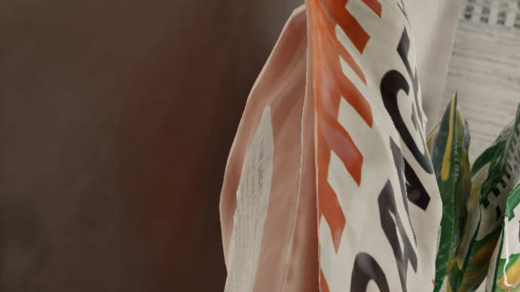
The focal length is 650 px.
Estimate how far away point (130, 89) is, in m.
0.089
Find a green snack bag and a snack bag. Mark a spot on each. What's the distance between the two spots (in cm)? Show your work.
Green snack bag: at (512, 259), depth ≈ 37.1 cm
Snack bag: at (331, 184), depth ≈ 6.3 cm
Offset in the image plane ≈ 13.3 cm
Depth offset = 37.1 - 6.3 = 30.8 cm
Total distance = √(offset in the image plane² + depth offset²) = √(13.3² + 30.8²) = 33.5 cm
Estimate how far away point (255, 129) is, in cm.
9.4
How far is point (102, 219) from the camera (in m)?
0.091
